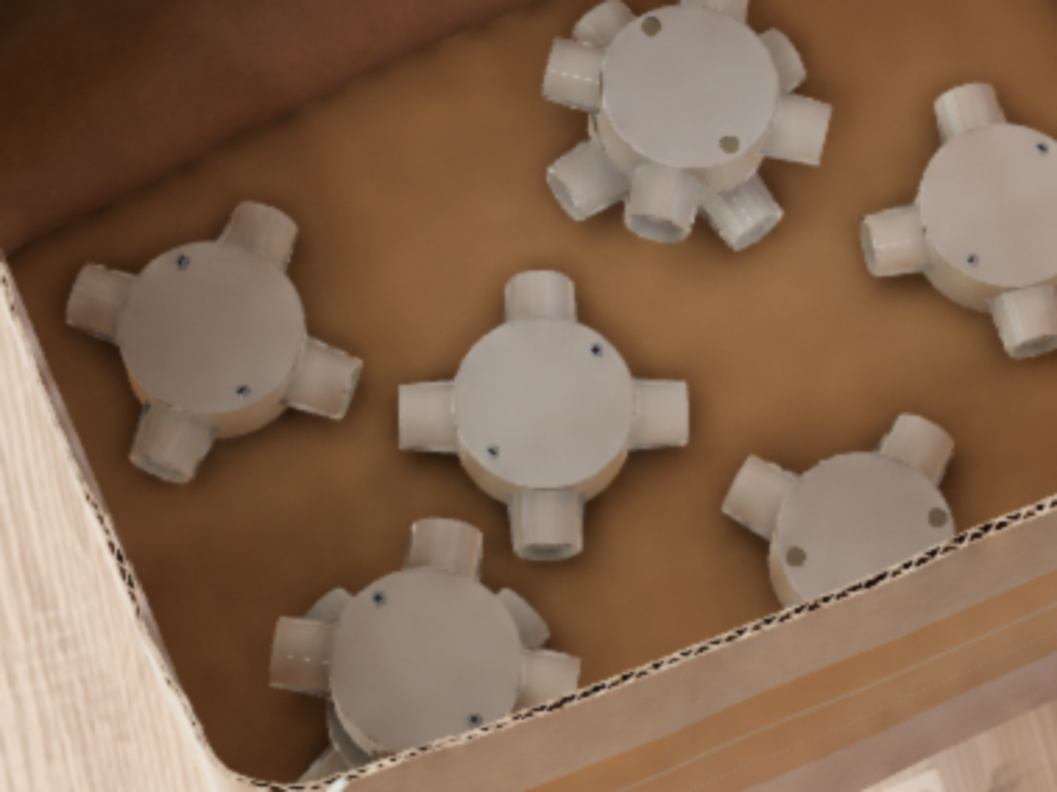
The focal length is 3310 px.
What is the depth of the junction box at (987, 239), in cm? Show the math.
True size ≈ 6.8 cm
Edge pixels: (952, 300), (1049, 136)
Size in the image = √((1049 − 952)² + (300 − 136)²) = 191 px
Depth = focal length × true size ÷ size in the image = 3310 × 6.8 ÷ 191 = 117.8 cm
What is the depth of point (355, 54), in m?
1.176
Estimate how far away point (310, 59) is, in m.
1.162
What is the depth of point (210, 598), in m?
1.130
